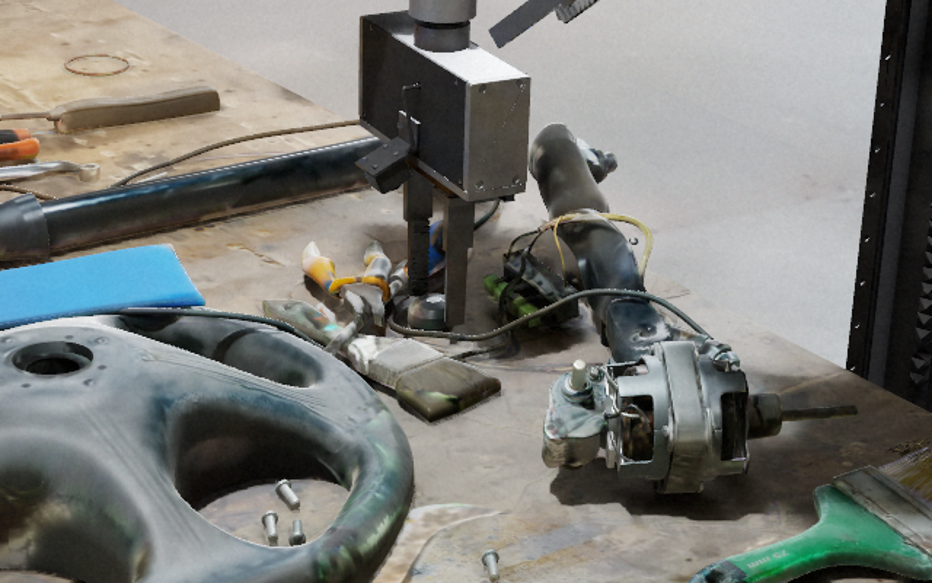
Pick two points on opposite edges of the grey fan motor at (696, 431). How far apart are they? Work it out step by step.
Physical size ≈ 8.0 cm
Endpoints: (682, 492), (713, 360)
Apparent size = √((713 − 682)² + (492 − 360)²) = 136 px
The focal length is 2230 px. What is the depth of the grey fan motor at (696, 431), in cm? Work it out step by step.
Depth = focal length × physical size ÷ apparent size = 2230 × 8.0 ÷ 136 = 131.2 cm
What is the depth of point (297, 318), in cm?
149.1
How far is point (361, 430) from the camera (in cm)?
131.0
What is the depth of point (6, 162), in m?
1.782
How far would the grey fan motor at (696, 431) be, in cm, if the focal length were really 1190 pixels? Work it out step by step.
Depth = focal length × physical size ÷ apparent size = 1190 × 8.0 ÷ 136 = 70.0 cm
